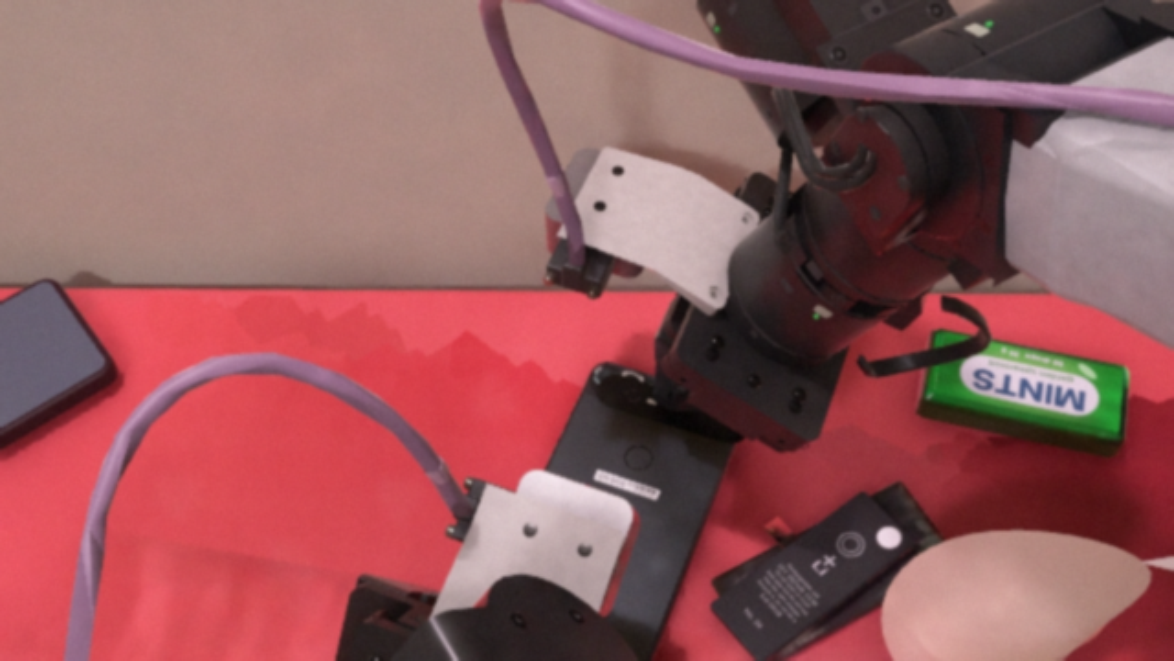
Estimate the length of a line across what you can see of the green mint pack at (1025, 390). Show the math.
Real size ≈ 4.4 cm
Edge pixels: (1016, 438), (1035, 347)
Size in the image = √((1035 - 1016)² + (438 - 347)²) = 93 px
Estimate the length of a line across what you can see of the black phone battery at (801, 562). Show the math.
Real size ≈ 4.7 cm
Edge pixels: (770, 522), (836, 607)
Size in the image = √((836 - 770)² + (607 - 522)²) = 108 px
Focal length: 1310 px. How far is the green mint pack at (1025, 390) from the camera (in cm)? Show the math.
Distance = focal length · real size / size in the image = 1310 · 4.4 / 93 = 62.0 cm
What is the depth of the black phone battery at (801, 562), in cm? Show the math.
Distance = focal length · real size / size in the image = 1310 · 4.7 / 108 = 57.0 cm
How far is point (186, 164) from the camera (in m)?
0.615
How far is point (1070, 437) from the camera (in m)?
0.585
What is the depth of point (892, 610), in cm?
53.2
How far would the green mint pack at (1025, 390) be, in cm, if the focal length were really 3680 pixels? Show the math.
Distance = focal length · real size / size in the image = 3680 · 4.4 / 93 = 174.1 cm
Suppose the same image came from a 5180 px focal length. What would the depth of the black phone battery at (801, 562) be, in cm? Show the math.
Distance = focal length · real size / size in the image = 5180 · 4.7 / 108 = 225.4 cm
